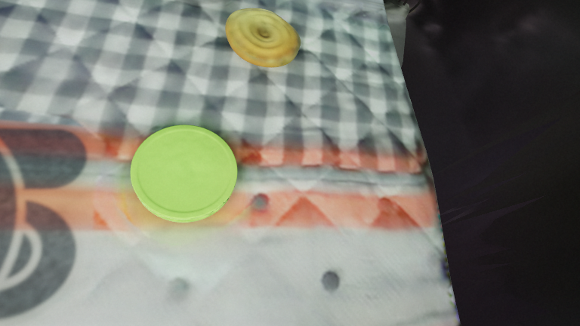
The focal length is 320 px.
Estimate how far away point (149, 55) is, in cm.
16.0
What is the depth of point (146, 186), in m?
0.129
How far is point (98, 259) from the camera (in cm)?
12.2
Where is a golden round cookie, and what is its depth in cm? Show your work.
Position in the image: (259, 38)
Opposite edges: (226, 20), (296, 55)
Size in the image = √((296 − 226)² + (55 − 20)²) = 78 px
Physical size ≈ 4.3 cm
Distance from the camera = focal length × physical size ÷ size in the image = 320 × 4.3 ÷ 78 = 17.6 cm
